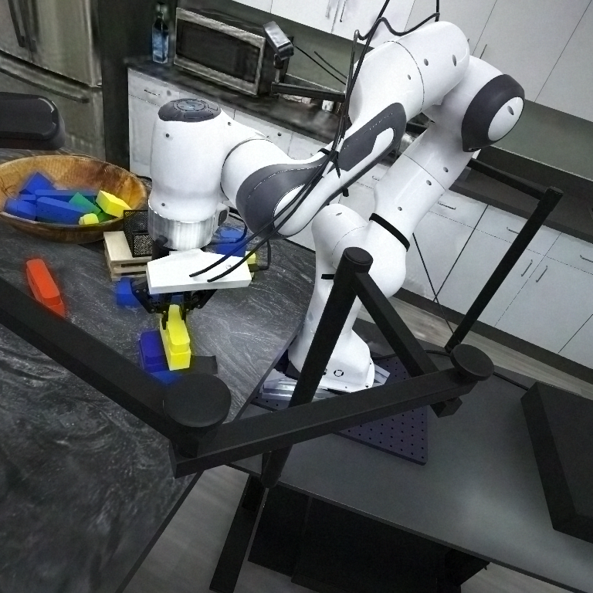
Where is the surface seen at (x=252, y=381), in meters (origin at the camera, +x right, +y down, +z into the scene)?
(-0.084, 0.163, 0.804)

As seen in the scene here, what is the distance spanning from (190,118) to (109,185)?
780mm

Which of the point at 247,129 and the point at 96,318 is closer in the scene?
the point at 247,129

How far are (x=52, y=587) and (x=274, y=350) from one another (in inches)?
20.00

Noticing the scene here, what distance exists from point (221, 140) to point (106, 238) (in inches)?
21.84

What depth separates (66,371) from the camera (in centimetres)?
72.8

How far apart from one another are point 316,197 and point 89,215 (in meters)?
0.636

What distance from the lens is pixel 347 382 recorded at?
3.306ft

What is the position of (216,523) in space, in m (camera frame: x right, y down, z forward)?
(-0.288, 0.817, 1.514)

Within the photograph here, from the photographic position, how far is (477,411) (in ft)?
3.737

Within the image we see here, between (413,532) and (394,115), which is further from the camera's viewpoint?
(413,532)

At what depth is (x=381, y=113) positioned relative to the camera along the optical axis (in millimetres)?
532

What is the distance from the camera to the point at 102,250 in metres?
0.997

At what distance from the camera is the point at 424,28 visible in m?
0.581

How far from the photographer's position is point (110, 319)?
840 mm

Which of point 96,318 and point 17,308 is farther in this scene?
point 96,318

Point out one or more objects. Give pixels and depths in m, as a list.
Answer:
- yellow building block (175, 359): 0.670 m
- black mesh tray (130, 234): 0.892 m
- blue-purple block (154, 342): 0.720 m
- blue block (57, 211): 0.968 m

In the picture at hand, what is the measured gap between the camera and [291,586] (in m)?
1.418
